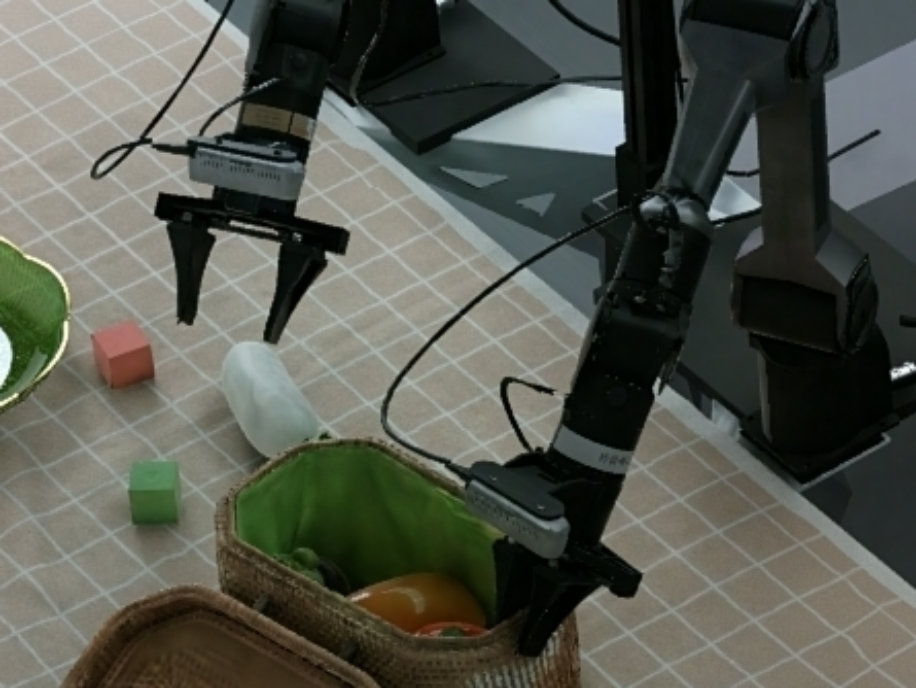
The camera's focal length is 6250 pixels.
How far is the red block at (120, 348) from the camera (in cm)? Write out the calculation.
Real span: about 4.8 cm
Opposite edges: (113, 325), (133, 385)
Span in the image = sqrt((133 - 113)^2 + (385 - 325)^2) = 63 px
Depth = focal length * real span / span in the image = 6250 * 4.8 / 63 = 476.2 cm
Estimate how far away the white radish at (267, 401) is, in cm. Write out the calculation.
Real span: about 5.1 cm
Opposite edges: (238, 422), (293, 384)
Span in the image = sqrt((293 - 238)^2 + (422 - 384)^2) = 67 px
Depth = focal length * real span / span in the image = 6250 * 5.1 / 67 = 475.7 cm
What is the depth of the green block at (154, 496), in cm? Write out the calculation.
Real span: about 4.8 cm
Opposite edges: (154, 461), (154, 525)
Span in the image = 525 - 461 = 64 px
Depth = focal length * real span / span in the image = 6250 * 4.8 / 64 = 468.8 cm
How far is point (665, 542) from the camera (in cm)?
459.8
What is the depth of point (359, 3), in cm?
498.9
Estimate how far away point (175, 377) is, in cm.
478.8
